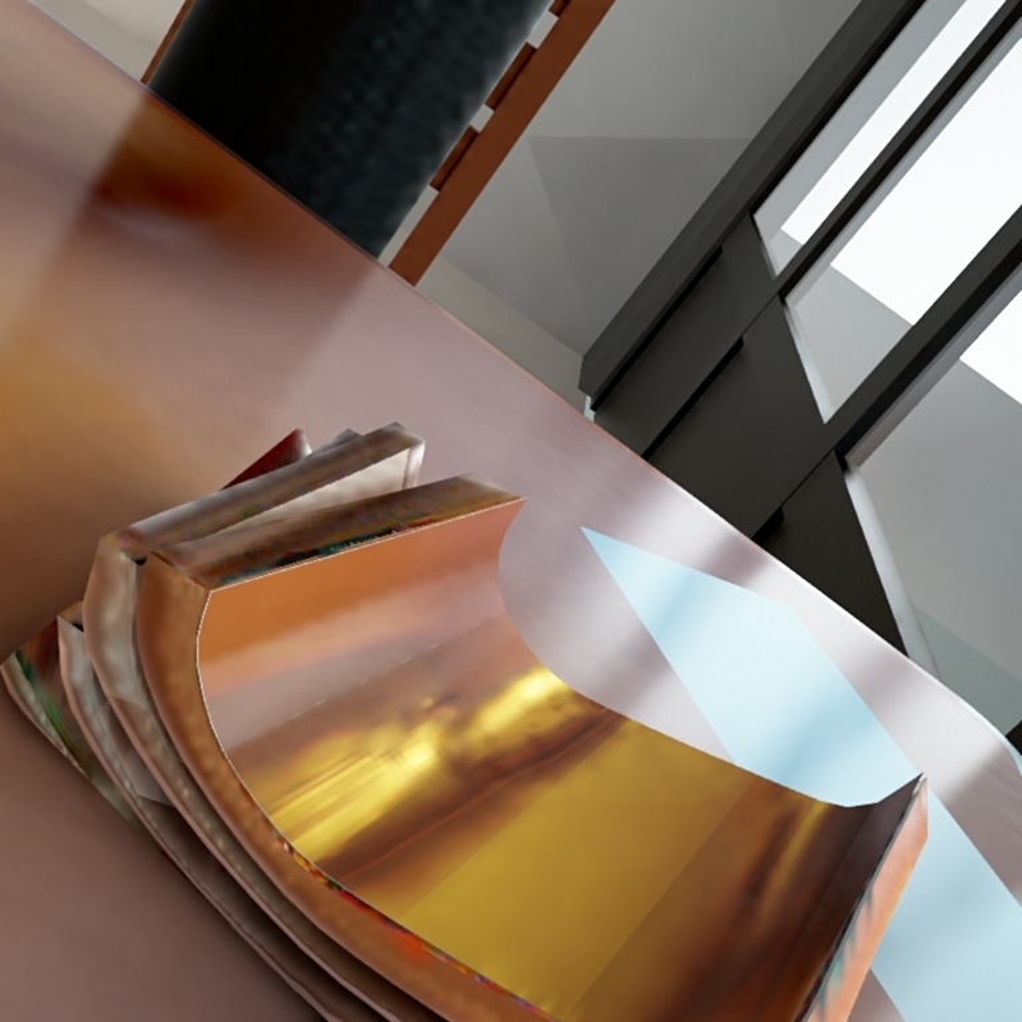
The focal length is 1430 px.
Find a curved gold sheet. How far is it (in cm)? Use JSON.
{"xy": [729, 888], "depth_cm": 23.7}
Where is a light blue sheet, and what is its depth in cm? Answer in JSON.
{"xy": [764, 709], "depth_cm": 42.3}
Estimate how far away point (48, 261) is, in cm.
38.6
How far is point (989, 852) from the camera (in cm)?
44.5
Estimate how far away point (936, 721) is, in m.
0.52
